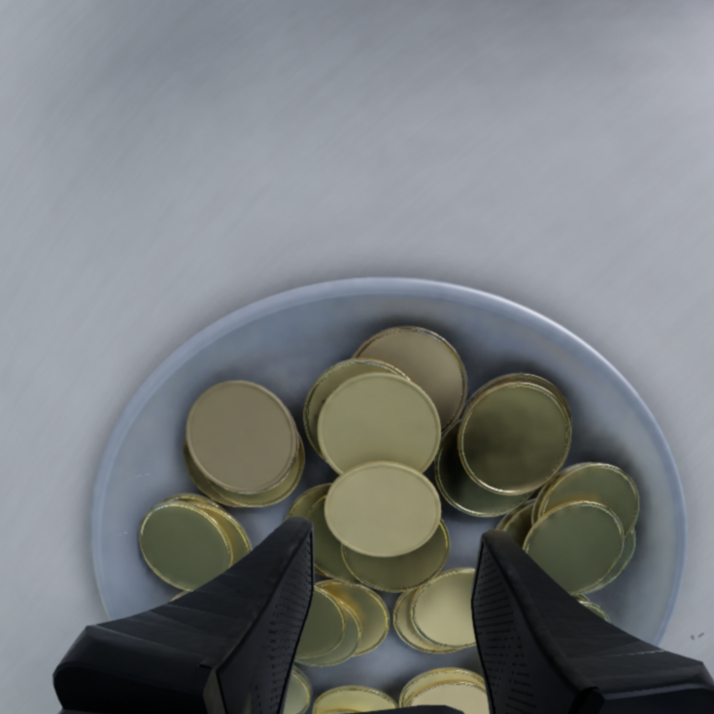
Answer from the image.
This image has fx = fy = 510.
Q1. which one closer to camera, point (x=343, y=391) or point (x=5, y=366)?
A1. point (x=343, y=391)

Q2. How far away does point (x=119, y=586) sit from the point where this was shot in inches?
A2. 6.0

Q3. Distance of the dull brownish-gold coin at (x=253, y=450) from the lens in inches?
A3. 5.7

